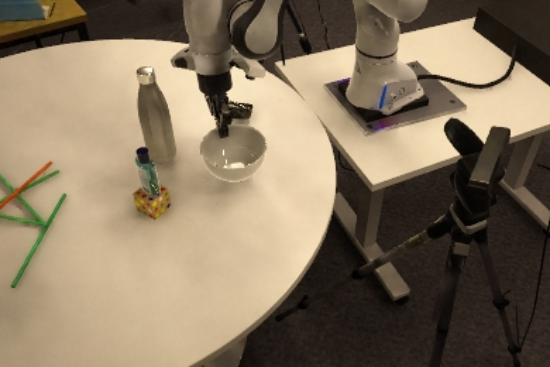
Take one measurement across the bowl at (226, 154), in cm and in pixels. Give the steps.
Real size: about 15.3 cm
Edges: (200, 153), (266, 153)
Size in pixels = 266 - 200 = 66 px
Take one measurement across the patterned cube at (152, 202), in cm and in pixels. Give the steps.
Real size: about 7.6 cm
Edges: (135, 206), (170, 199)
Size in pixels = sqrt((170 - 135)^2 + (206 - 199)^2) = 36 px
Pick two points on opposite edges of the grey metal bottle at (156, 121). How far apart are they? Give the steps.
Real size: about 6.6 cm
Edges: (141, 125), (170, 119)
Size in pixels = sqrt((170 - 141)^2 + (125 - 119)^2) = 30 px
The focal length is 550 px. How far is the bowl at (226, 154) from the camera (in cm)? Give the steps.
Depth = focal length * real size / size in pixels = 550 * 15.3 / 66 = 127.5 cm
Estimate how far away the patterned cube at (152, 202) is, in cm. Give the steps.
Depth = focal length * real size / size in pixels = 550 * 7.6 / 36 = 116.1 cm
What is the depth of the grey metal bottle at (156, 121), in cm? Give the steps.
Depth = focal length * real size / size in pixels = 550 * 6.6 / 30 = 121.0 cm
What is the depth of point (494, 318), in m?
1.94
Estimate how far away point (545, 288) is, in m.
2.04
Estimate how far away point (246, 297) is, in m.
1.09
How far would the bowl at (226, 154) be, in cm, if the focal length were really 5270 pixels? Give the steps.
Depth = focal length * real size / size in pixels = 5270 * 15.3 / 66 = 1221.7 cm
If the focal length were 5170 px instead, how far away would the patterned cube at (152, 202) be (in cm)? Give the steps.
Depth = focal length * real size / size in pixels = 5170 * 7.6 / 36 = 1091.4 cm
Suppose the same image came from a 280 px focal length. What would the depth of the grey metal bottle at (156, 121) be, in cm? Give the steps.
Depth = focal length * real size / size in pixels = 280 * 6.6 / 30 = 61.6 cm
